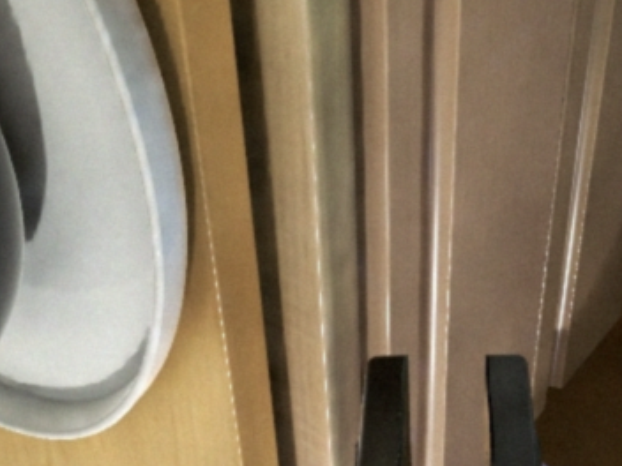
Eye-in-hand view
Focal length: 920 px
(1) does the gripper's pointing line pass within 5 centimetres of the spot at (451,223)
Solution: No
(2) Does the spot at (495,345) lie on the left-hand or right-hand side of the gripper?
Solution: Right
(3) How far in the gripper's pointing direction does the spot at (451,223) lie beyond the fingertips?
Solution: ~18.1 centimetres
